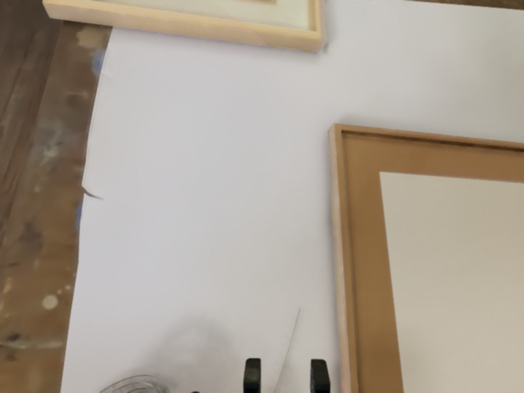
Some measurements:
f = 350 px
Image-frame vertical shift to point the jaws at pixel (411, 389): down
sideways move to pixel (411, 389) (inches; use signs: + is right): 3.9
forward gripper travel left to pixel (250, 8) (inches): 8.9
sideways and up-down gripper shift to pixel (250, 8) (inches; positive means right and down): (-1.3, -9.5)
fingertip approach offset of pixel (411, 389) (inches): 2.7
pixel (148, 277) gripper-relative location (inches; use signs: + is right and down and forward): (-4.1, -0.5, 3.4)
